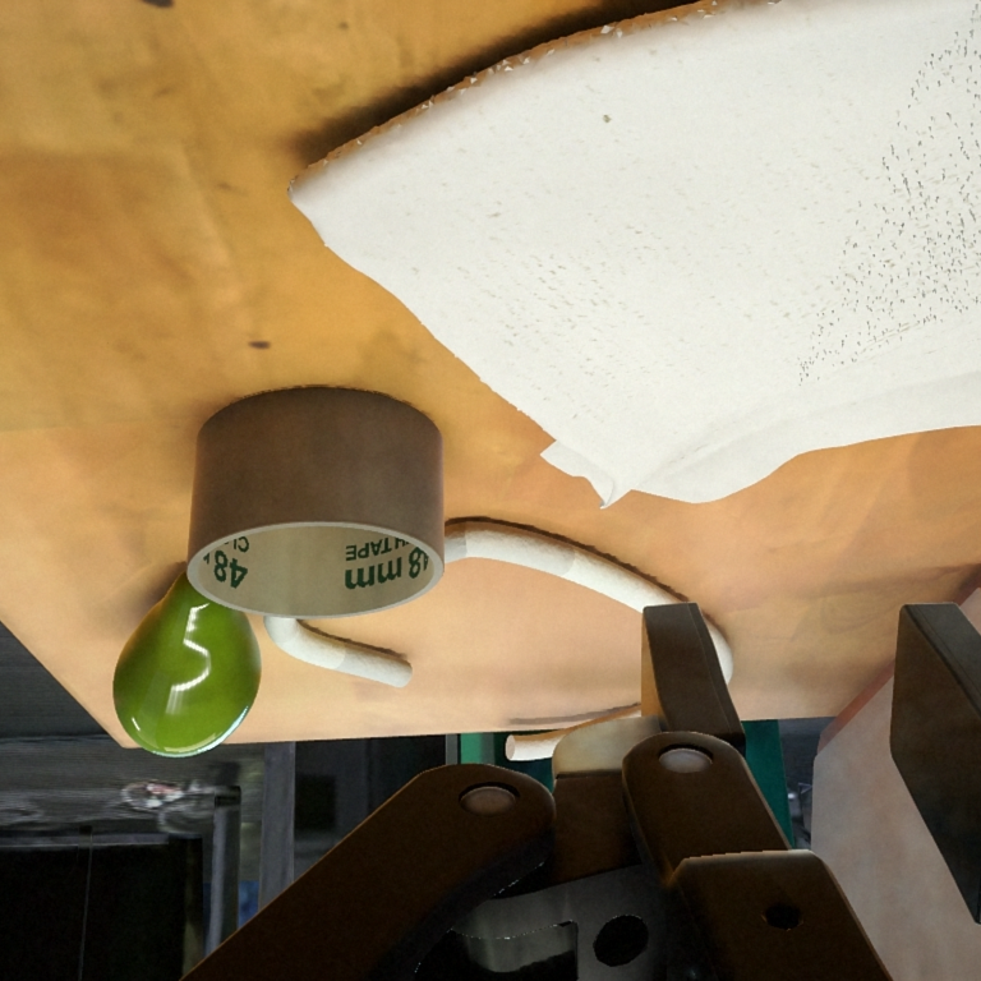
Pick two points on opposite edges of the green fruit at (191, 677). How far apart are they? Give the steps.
Real size ≈ 6.1 cm
Edge pixels: (130, 634), (245, 716)
Size in the image = √((245 - 130)² + (716 - 634)²) = 141 px
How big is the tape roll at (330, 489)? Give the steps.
Real size ≈ 8.2 cm
Edge pixels: (191, 503), (444, 503)
Size in the image = 444 - 191 = 253 px
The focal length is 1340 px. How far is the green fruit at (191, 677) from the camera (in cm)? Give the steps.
Depth = focal length · real size / size in the image = 1340 · 6.1 / 141 = 58.0 cm
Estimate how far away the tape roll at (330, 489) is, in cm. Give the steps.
Depth = focal length · real size / size in the image = 1340 · 8.2 / 253 = 43.4 cm
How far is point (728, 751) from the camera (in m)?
0.124
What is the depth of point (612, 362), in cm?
40.8
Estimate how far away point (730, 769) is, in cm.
12.1
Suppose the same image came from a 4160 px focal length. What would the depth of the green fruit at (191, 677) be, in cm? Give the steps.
Depth = focal length · real size / size in the image = 4160 · 6.1 / 141 = 180.0 cm
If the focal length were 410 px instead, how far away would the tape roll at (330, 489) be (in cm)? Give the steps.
Depth = focal length · real size / size in the image = 410 · 8.2 / 253 = 13.3 cm
